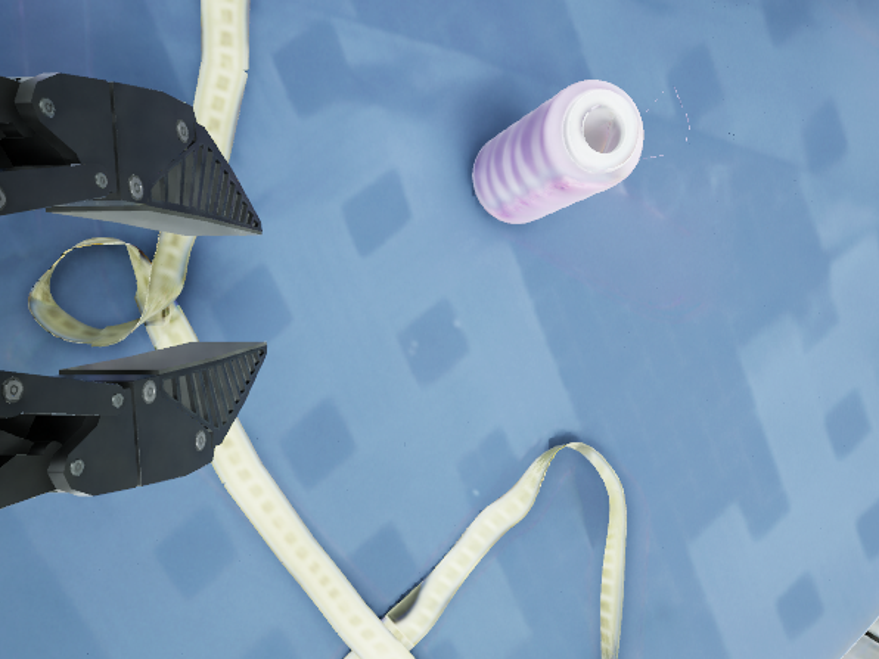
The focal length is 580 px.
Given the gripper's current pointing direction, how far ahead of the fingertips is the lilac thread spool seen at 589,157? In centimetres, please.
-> 2.3 cm
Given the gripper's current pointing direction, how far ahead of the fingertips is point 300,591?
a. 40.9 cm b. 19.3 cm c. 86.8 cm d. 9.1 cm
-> d
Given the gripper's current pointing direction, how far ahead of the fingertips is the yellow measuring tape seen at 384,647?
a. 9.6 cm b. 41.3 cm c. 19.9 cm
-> a
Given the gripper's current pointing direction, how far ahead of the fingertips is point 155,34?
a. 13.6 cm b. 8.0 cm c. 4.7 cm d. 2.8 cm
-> b
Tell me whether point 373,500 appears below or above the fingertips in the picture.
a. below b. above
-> a
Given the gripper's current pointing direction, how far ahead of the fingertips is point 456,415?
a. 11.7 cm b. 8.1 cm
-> a
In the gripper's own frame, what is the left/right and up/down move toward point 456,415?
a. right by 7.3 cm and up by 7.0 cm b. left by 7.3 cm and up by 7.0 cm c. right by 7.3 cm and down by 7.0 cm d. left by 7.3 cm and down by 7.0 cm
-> c
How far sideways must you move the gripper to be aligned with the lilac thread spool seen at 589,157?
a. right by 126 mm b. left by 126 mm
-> a
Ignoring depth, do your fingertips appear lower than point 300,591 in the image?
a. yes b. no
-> b
